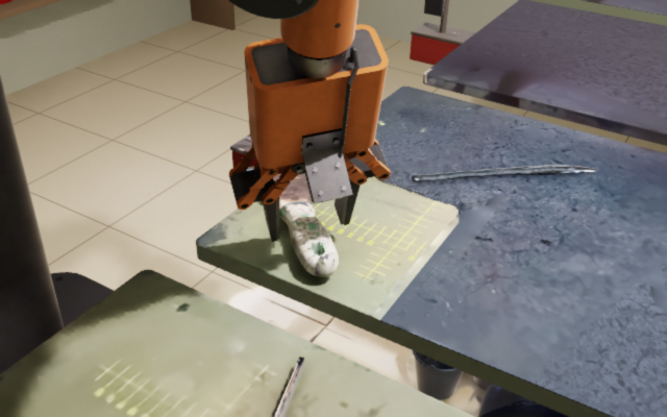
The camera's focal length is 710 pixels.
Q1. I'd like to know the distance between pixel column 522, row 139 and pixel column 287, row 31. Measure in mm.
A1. Approximately 450 mm.

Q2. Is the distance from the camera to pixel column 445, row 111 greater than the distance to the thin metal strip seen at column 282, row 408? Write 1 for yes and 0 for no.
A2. 1

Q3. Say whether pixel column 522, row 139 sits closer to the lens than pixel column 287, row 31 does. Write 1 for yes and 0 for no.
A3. 0

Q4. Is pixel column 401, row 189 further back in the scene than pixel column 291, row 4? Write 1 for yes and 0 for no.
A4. 1

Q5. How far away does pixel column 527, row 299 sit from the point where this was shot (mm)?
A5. Approximately 555 mm.

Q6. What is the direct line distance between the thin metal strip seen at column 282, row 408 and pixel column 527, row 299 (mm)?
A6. Approximately 221 mm.

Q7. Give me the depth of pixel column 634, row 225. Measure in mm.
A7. Approximately 644 mm.

